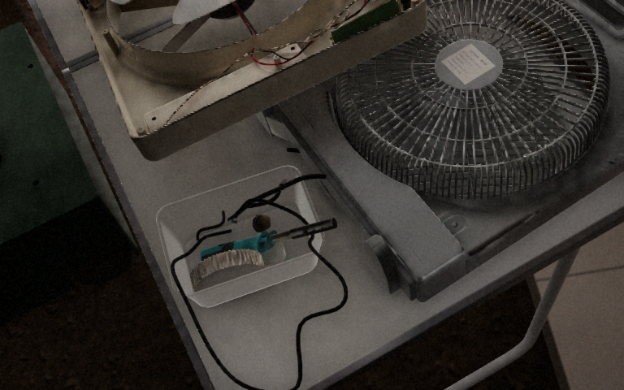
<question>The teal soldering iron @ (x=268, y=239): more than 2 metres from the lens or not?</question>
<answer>no</answer>
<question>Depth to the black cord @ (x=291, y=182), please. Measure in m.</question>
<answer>Roughly 0.81 metres from the viewpoint.</answer>
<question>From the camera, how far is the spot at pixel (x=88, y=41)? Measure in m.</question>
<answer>1.07 metres from the camera.</answer>
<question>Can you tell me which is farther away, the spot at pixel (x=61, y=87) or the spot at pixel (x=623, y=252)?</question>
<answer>The spot at pixel (x=61, y=87).</answer>
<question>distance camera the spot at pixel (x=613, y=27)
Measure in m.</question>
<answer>Roughly 0.89 metres from the viewpoint.</answer>
